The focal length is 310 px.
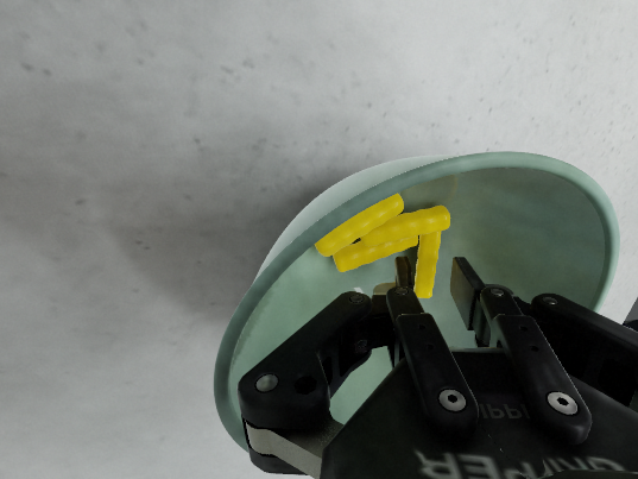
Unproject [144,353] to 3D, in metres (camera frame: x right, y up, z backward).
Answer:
(-0.100, -0.068, -0.205)

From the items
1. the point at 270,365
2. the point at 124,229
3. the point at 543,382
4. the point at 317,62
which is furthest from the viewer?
the point at 124,229

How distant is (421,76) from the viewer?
0.146m

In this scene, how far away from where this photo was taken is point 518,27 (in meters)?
0.140

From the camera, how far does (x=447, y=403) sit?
0.065m

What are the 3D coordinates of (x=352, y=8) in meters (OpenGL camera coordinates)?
(0.016, 0.094, -0.129)

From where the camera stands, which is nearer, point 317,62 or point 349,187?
point 349,187

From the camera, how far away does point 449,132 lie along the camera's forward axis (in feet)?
0.533

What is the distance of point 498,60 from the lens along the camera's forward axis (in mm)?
147

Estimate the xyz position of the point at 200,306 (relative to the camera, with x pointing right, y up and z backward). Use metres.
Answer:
(-0.065, -0.039, -0.194)

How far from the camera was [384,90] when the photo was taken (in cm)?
14.7

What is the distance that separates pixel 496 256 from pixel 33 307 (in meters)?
0.240

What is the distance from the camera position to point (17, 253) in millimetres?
162

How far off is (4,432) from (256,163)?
0.224 meters

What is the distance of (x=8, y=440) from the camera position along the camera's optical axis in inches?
8.73

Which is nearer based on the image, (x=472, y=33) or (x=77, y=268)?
(x=472, y=33)

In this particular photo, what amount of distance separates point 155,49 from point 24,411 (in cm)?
21.9

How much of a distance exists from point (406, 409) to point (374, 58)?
0.140 m

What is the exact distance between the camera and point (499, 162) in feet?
0.248

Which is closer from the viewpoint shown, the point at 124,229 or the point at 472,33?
the point at 472,33

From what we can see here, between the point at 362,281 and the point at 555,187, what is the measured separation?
0.121 meters

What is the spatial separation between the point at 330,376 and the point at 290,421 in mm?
30

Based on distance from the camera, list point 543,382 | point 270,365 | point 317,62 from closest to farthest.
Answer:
point 543,382 → point 270,365 → point 317,62
